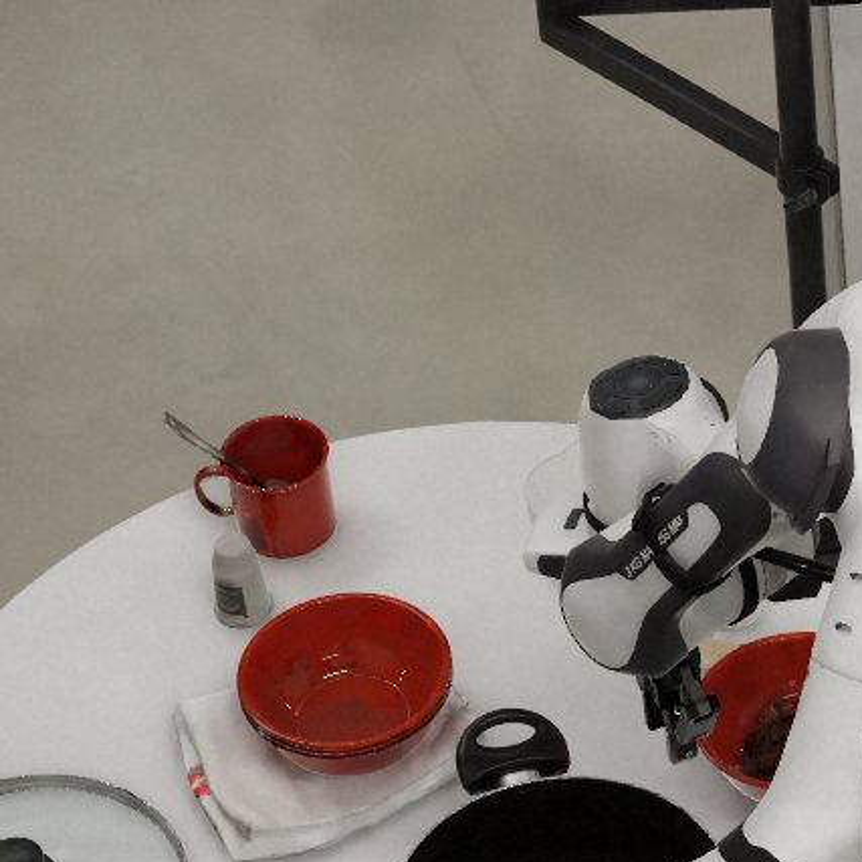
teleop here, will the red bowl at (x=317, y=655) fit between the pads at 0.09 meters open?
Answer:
no
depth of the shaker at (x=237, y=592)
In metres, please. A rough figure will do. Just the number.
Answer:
3.6
